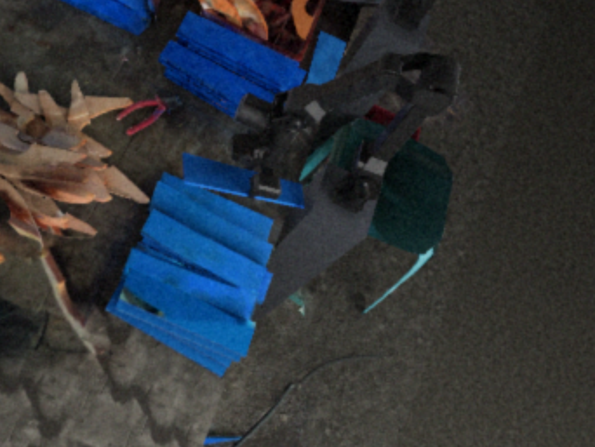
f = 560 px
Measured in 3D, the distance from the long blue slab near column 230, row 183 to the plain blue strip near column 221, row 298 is 0.8 feet.
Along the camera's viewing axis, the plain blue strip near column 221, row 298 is 3.9 feet out.
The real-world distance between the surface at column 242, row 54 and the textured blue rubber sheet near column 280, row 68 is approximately 0.3 feet.
